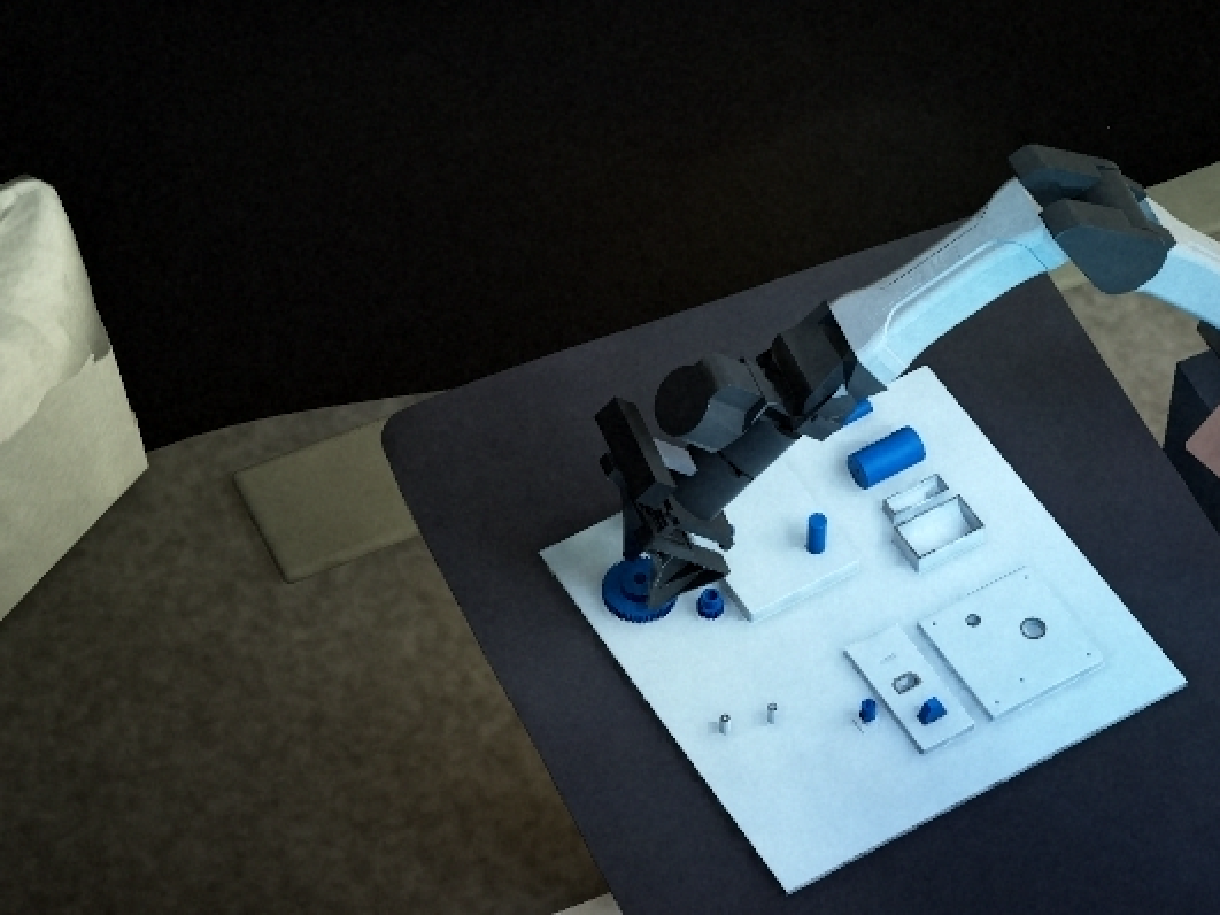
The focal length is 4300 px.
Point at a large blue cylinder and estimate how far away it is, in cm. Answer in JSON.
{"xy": [876, 454], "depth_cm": 357.5}
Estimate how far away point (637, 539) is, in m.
3.396
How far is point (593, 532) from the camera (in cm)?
356.1
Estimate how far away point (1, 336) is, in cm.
424.1
